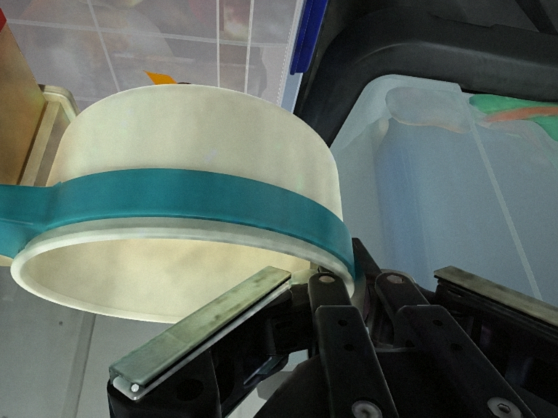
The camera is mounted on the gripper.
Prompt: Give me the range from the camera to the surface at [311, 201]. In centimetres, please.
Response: 11.7cm

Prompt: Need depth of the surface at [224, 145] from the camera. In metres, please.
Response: 0.111m

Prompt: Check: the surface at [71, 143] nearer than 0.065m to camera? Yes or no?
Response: no

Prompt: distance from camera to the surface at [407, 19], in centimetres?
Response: 33.9cm

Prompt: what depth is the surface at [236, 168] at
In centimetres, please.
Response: 10.8cm

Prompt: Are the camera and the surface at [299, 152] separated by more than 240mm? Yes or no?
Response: no

